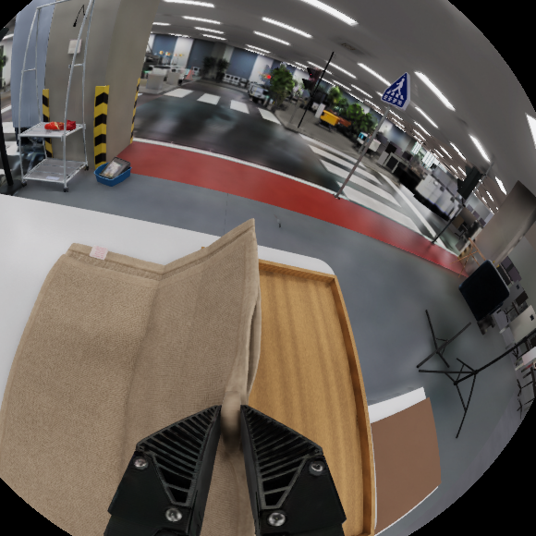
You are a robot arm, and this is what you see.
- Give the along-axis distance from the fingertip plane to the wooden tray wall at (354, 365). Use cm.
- About 18.6 cm along the axis.
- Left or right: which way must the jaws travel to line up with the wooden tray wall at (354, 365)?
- Going by the photo, right.
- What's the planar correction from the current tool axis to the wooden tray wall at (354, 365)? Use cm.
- It's 18.2 cm right and 9.6 cm down in the gripper's frame.
